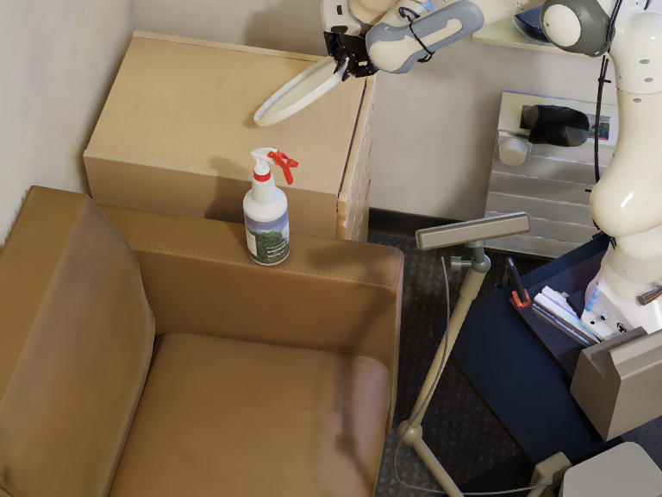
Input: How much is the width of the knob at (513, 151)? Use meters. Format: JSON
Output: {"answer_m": 0.06}
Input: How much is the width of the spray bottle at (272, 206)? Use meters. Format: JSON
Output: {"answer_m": 0.08}
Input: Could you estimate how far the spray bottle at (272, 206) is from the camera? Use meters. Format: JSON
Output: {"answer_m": 2.39}
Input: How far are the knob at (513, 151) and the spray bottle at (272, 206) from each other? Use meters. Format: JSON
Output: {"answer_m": 0.72}
